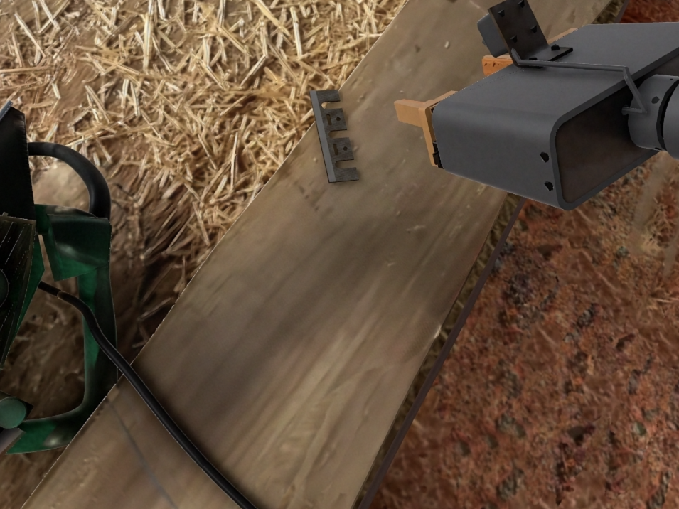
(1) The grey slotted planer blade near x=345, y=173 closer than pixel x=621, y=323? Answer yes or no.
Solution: yes
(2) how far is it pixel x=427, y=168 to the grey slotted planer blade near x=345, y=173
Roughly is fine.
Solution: 7 cm
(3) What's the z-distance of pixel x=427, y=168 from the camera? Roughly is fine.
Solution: 55 cm
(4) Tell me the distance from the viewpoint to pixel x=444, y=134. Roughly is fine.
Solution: 36 cm
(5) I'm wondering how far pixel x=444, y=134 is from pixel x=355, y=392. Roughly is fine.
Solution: 20 cm
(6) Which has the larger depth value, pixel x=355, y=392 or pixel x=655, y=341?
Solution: pixel x=655, y=341
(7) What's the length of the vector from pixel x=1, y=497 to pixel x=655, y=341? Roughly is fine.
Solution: 145 cm
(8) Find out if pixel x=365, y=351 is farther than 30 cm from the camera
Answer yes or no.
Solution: yes
